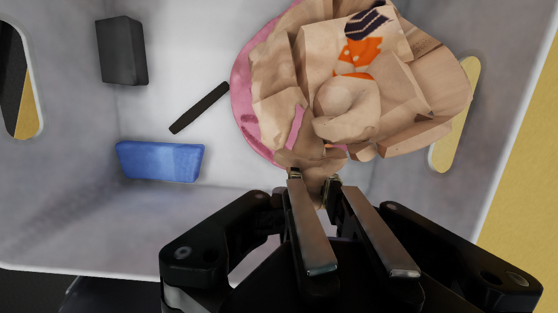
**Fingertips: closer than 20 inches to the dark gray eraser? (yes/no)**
Yes

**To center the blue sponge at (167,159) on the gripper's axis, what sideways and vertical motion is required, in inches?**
Left 6.8 inches; down 1.0 inches

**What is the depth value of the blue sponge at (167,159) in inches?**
11.4 inches

